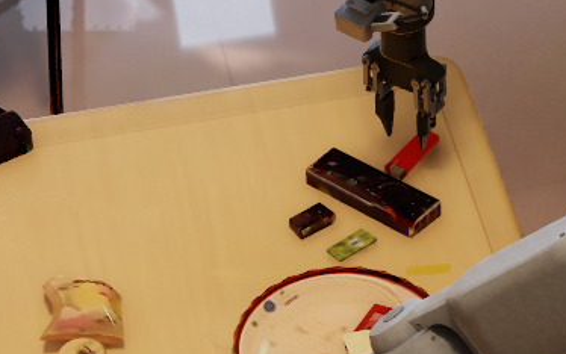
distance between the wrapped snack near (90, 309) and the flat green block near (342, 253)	0.29 meters
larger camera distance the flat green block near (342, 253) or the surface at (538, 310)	the flat green block near (342, 253)
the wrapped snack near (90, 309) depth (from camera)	3.38 meters
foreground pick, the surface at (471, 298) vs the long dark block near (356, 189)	the surface at (471, 298)
